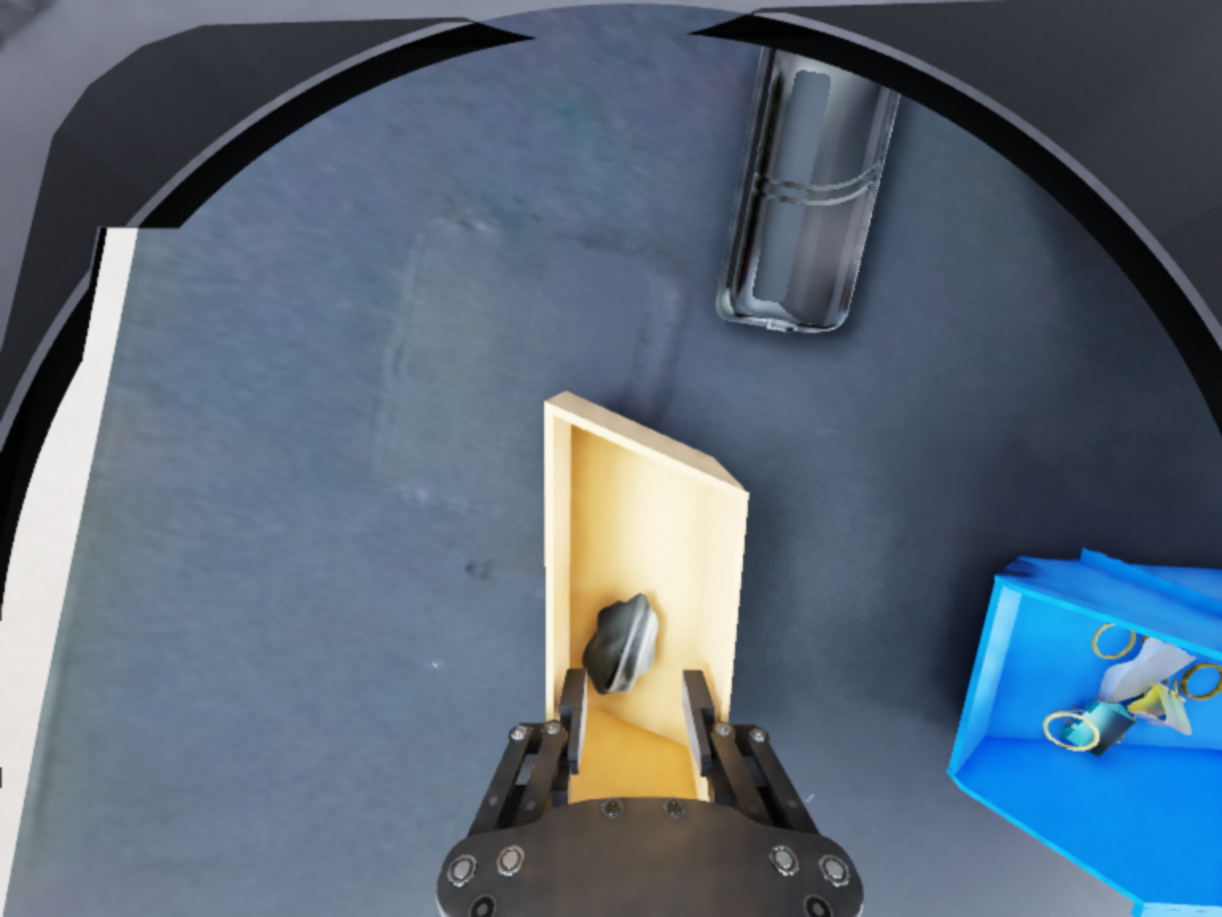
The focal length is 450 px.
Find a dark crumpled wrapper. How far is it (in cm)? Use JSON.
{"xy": [630, 631], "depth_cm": 18.8}
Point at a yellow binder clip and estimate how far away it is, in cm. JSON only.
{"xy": [1171, 702], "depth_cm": 21.8}
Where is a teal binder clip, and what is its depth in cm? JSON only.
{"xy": [1097, 712], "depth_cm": 22.1}
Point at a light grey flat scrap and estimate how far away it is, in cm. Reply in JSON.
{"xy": [1122, 685], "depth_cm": 22.0}
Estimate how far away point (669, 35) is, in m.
0.175
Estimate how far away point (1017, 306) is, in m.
0.194
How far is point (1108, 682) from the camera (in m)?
0.223
